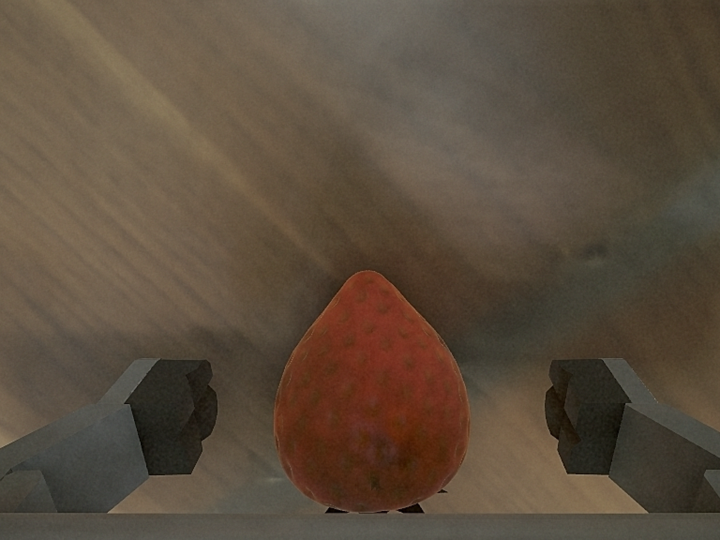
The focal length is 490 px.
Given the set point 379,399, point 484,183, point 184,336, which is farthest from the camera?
point 184,336

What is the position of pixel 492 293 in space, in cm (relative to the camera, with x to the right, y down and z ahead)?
(3.3, 0.6, 12.0)

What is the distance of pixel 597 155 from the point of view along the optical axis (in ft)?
0.345

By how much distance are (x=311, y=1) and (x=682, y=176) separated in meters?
0.089

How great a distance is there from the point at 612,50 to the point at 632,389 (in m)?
0.069

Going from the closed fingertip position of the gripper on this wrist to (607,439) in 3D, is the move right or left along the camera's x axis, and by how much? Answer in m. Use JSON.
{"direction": "right", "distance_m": 0.042}

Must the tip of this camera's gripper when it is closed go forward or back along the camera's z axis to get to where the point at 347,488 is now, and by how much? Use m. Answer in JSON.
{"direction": "back", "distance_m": 0.021}

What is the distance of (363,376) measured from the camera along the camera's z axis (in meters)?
0.091

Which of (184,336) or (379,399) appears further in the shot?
(184,336)

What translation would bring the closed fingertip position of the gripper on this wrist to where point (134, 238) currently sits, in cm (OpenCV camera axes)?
(-5.9, -3.3, 1.1)

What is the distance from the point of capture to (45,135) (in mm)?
113

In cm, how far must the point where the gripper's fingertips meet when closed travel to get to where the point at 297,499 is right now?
6.5

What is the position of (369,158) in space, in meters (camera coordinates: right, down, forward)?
(0.002, -0.025, 0.110)

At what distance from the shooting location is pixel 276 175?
113 mm

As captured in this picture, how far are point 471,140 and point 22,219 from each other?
0.107m

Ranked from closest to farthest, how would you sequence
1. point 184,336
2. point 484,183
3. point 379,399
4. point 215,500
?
1. point 379,399
2. point 484,183
3. point 184,336
4. point 215,500

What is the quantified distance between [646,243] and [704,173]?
19mm

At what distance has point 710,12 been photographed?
0.305 feet

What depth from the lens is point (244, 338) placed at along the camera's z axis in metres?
0.130

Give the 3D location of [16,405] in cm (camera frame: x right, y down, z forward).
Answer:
(-9.5, 3.8, 14.3)

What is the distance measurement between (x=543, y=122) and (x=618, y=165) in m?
0.020

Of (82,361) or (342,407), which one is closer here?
(342,407)

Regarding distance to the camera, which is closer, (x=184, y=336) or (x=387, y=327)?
(x=387, y=327)

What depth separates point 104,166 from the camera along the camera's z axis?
4.52 inches

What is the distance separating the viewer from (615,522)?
0.055 m

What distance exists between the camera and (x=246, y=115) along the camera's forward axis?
108 millimetres

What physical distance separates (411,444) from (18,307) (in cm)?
10.7
